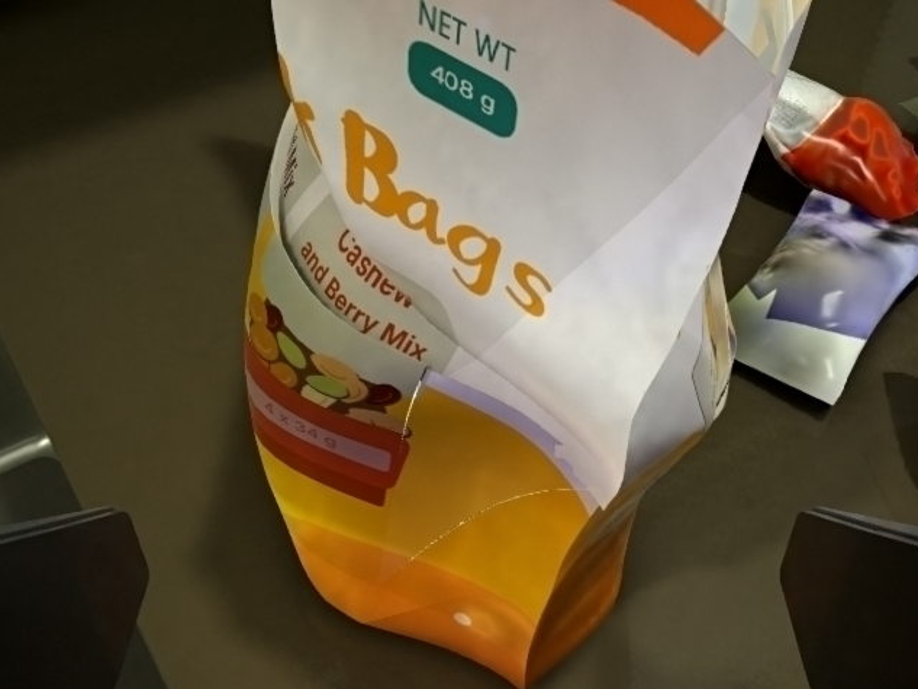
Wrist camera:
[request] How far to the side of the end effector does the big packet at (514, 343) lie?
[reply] 0.8cm to the right
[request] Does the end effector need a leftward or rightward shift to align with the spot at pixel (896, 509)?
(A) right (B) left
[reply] A
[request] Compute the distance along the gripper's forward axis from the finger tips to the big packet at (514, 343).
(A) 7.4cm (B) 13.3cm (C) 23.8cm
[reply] A
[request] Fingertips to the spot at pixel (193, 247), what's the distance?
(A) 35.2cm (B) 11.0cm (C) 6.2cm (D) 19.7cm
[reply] A
